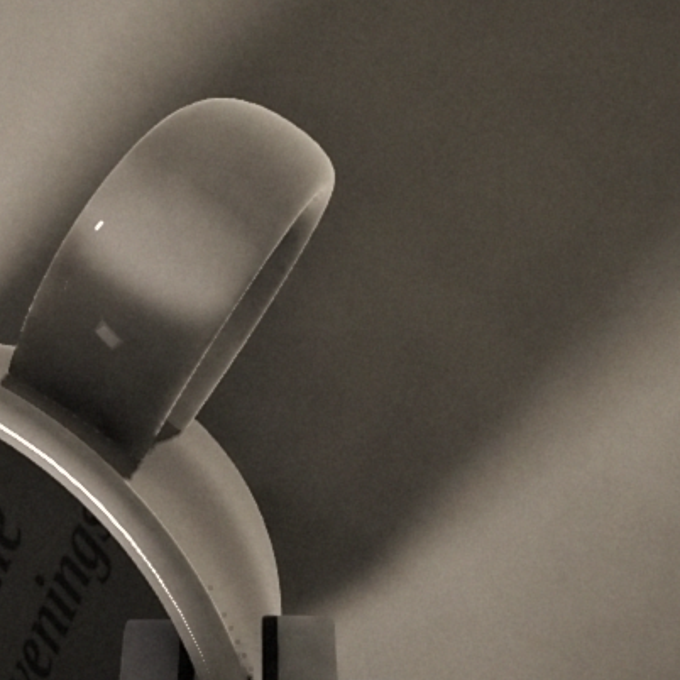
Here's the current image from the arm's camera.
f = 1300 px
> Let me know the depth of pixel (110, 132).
217 mm
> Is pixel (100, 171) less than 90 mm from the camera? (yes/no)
no
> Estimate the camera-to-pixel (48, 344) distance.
121 mm
